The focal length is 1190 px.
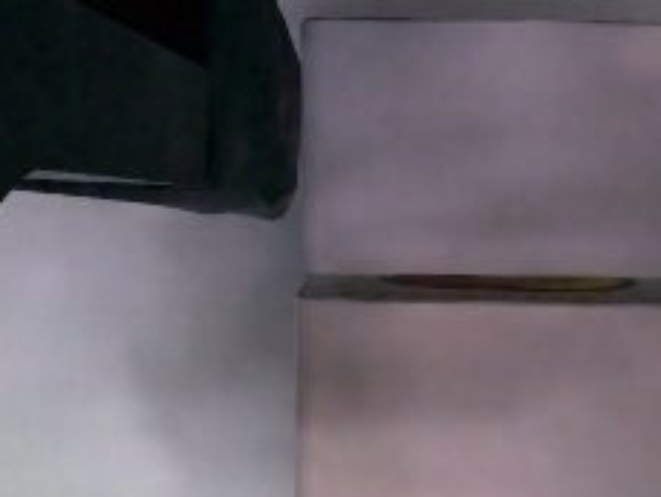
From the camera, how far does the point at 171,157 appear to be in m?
0.082

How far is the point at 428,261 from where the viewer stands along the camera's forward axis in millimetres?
98

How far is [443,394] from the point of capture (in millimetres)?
99

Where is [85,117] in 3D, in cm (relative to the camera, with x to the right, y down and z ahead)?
(-1.4, -0.7, 6.8)

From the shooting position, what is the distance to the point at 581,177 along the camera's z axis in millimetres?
96

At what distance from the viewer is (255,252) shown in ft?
0.447

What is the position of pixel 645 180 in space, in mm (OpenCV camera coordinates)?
(26, -6, 96)

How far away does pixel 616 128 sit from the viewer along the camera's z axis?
95mm

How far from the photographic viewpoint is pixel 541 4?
13.0 centimetres

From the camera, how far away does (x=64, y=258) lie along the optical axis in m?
0.138

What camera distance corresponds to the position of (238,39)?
0.094m

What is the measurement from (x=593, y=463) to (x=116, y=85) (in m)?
0.052

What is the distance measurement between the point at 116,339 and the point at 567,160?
6.4 cm

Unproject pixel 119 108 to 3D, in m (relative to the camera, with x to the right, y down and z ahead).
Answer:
(-0.012, -0.008, 0.073)

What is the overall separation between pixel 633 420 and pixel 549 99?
0.091 ft
